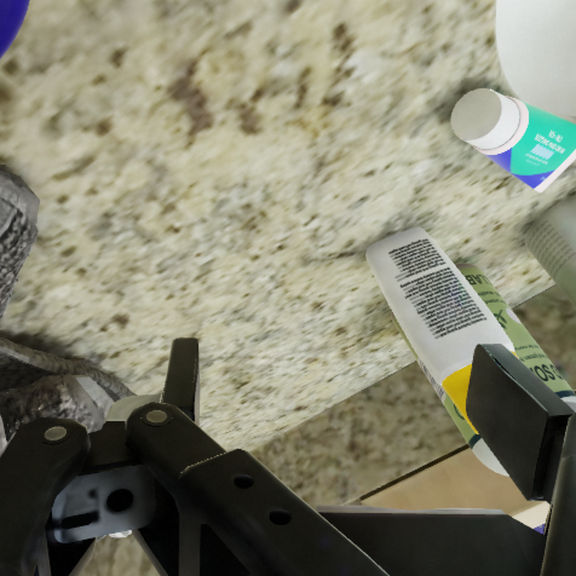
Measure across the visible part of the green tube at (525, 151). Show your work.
Physical size ≈ 3.4 cm
Endpoints: (510, 173), (552, 113)
Size in the image = √((552 - 510)² + (173 - 113)²) = 73 px
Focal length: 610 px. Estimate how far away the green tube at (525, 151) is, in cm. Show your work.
Depth = focal length · physical size / size in the image = 610 · 3.4 / 73 = 28.4 cm
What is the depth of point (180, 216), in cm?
27.6
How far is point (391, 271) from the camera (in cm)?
33.1
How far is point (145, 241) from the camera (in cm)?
28.2
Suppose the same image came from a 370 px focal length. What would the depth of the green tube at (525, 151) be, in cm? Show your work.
Depth = focal length · physical size / size in the image = 370 · 3.4 / 73 = 17.2 cm
